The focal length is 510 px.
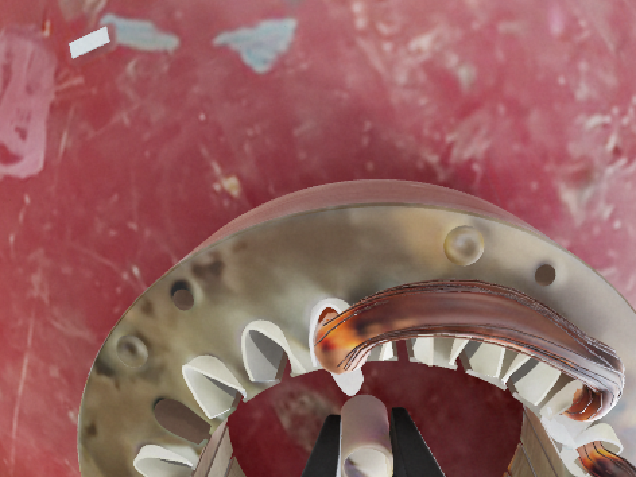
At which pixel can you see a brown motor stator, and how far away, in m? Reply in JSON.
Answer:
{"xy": [293, 289], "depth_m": 0.089}

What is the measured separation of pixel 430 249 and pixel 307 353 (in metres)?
0.029

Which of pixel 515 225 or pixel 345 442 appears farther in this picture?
pixel 345 442

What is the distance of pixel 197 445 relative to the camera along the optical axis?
0.099 meters

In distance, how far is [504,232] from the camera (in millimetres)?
84

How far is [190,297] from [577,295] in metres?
0.074

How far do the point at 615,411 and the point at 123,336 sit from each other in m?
0.102

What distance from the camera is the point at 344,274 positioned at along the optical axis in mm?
88

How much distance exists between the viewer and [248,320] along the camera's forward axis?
3.60 inches

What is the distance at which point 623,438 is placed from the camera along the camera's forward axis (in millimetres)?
91

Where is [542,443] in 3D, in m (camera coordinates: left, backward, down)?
(-0.058, -0.116, 0.053)

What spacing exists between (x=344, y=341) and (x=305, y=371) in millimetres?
14

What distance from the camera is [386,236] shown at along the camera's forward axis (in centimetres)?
8.6

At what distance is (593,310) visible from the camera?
86mm

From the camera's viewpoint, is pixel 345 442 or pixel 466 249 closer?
pixel 466 249

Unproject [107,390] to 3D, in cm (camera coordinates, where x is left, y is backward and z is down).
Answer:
(4.5, -9.8, 3.1)

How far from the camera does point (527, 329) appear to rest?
7.3 cm
